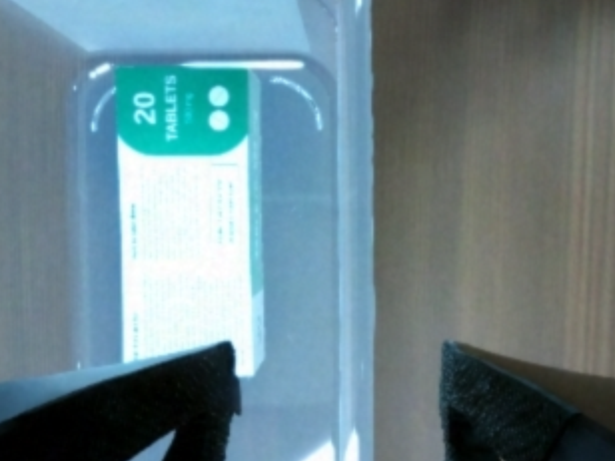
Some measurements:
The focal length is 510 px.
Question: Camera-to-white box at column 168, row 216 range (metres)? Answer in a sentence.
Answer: The white box at column 168, row 216 lies at roughly 0.199 metres from the camera.

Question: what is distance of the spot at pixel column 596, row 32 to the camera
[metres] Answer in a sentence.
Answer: The camera is separated from the spot at pixel column 596, row 32 by 0.203 metres.

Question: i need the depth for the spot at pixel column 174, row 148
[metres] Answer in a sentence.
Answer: The camera sees the spot at pixel column 174, row 148 at a depth of 0.198 metres.

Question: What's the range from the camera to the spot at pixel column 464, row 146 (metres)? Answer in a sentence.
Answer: The scene depth at the spot at pixel column 464, row 146 is 0.211 metres.

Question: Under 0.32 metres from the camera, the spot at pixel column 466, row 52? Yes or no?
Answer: yes

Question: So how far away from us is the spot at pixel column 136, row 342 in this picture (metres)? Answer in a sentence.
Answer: Seen from the camera, the spot at pixel column 136, row 342 lies at a depth of 0.203 metres.

